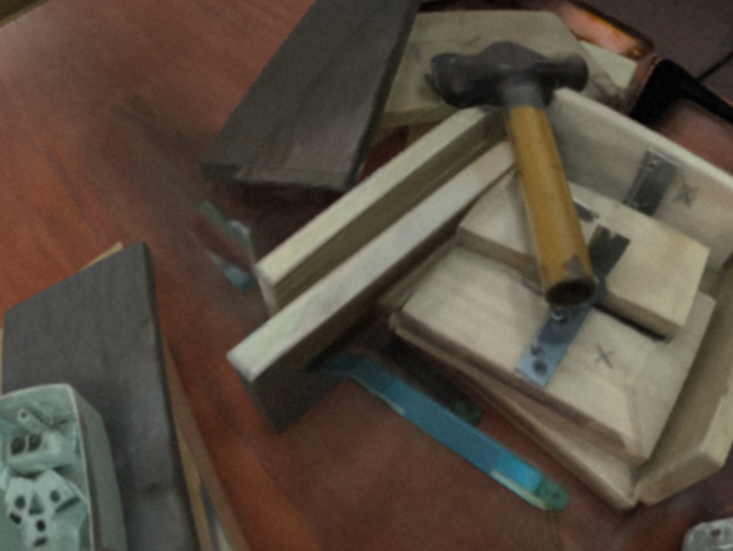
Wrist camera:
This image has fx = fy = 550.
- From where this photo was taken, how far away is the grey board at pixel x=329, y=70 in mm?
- It's about 368 millimeters away.
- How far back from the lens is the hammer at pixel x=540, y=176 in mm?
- 296 millimeters or so.
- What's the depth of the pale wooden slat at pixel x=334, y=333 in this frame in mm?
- Depth: 273 millimeters.
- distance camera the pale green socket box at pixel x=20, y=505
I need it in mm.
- The camera is 181 millimeters from the pale green socket box at pixel x=20, y=505.
